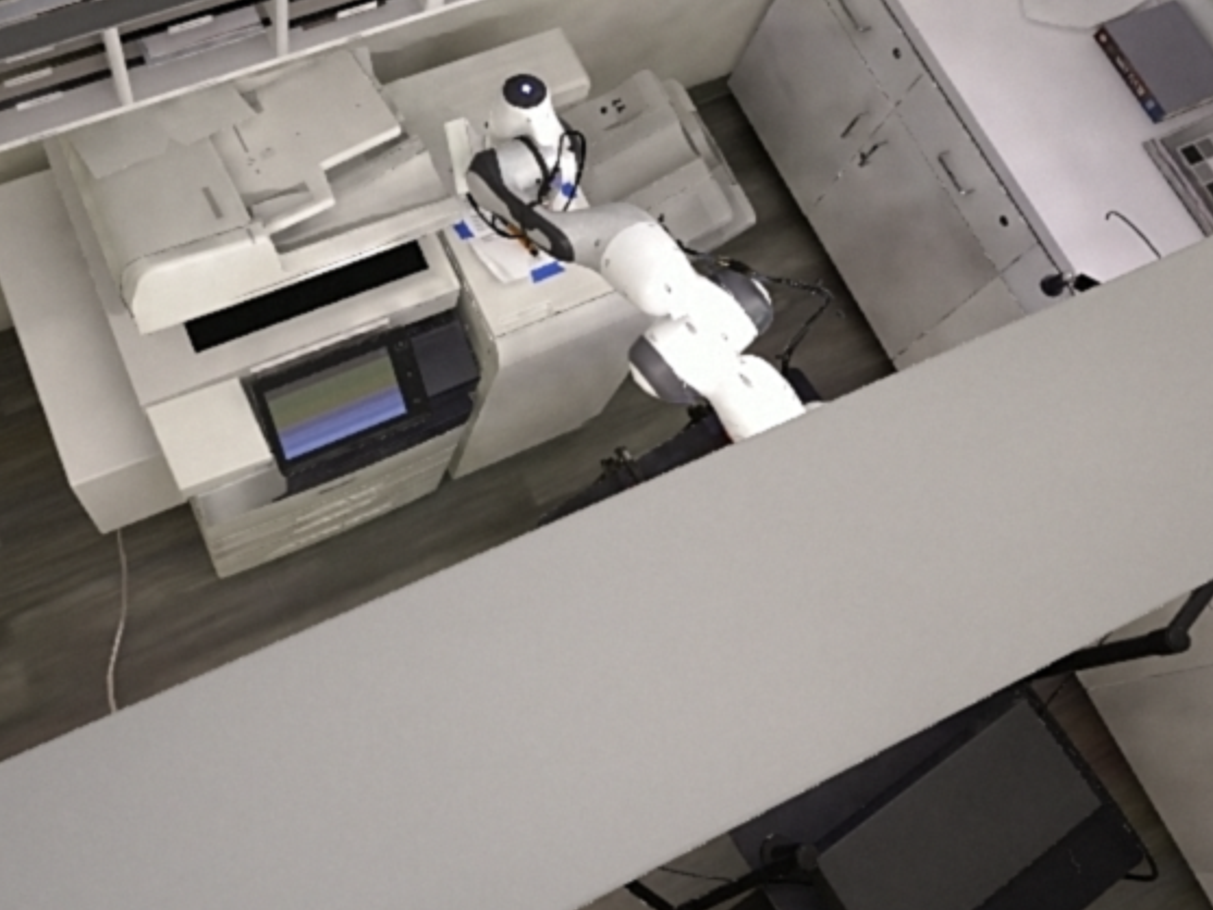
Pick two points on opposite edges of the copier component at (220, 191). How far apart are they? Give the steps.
Actual span ≈ 51.6 cm
Edge pixels: (98, 236), (404, 126)
Span in the image = √((404 - 98)² + (236 - 126)²) = 325 px
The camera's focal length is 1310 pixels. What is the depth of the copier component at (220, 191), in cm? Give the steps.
Distance = focal length · actual span / span in the image = 1310 · 51.6 / 325 = 208.0 cm
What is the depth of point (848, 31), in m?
3.046
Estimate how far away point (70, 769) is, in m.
0.732
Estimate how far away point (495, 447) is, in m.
2.960
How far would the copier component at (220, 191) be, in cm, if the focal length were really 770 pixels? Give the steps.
Distance = focal length · actual span / span in the image = 770 · 51.6 / 325 = 122.3 cm
